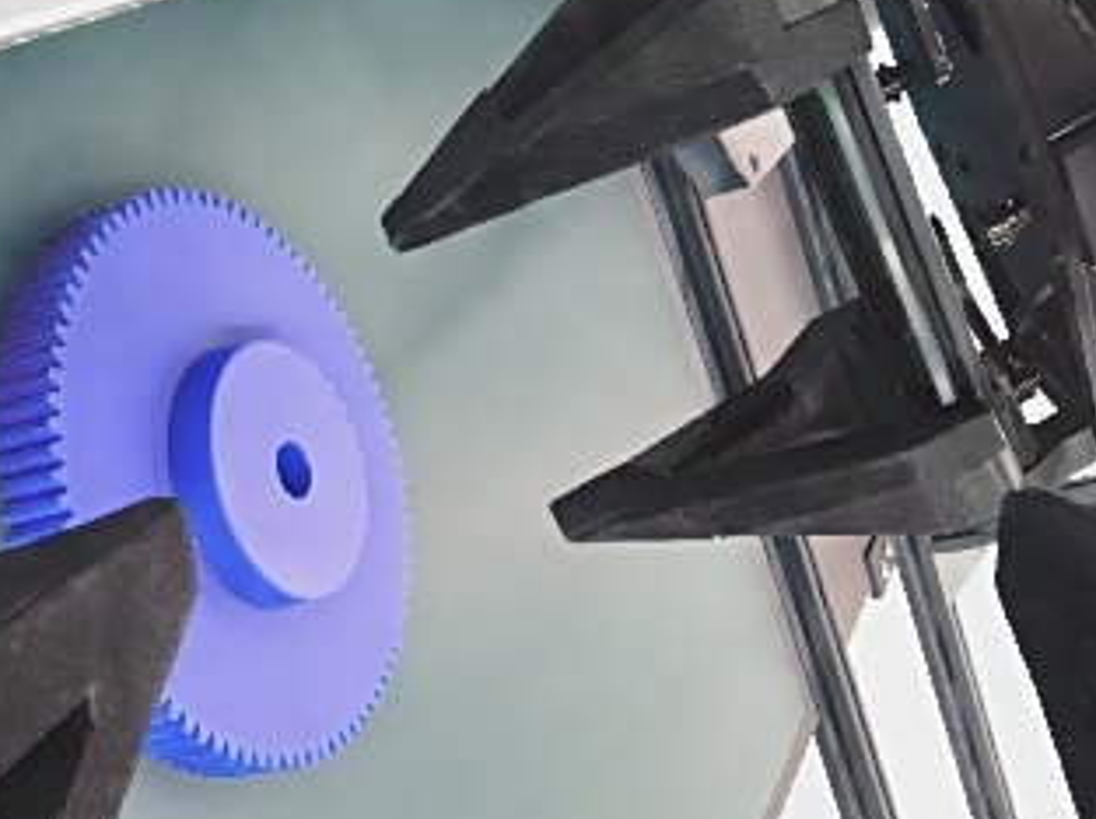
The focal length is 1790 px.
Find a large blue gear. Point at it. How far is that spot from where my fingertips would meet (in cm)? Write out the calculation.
Where the fingertips would meet: pixel (595, 528), depth ~ 16.6 cm
Large blue gear: pixel (169, 355), depth ~ 35.7 cm
Forward = object depth - fingertip depth = 35.7 - 16.6 = 19.1 cm
Right of the fingertips ~ -9.1 cm
Down from the fingertips ~ -4.1 cm
Distance = sqrt(forward**2 + right**2 + down**2) = sqrt(19.1**2 + (-9.1)**2 + (-4.1)**2) = 21.6 cm
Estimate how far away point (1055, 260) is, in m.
0.333
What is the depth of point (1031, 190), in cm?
32.9
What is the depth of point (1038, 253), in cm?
34.8
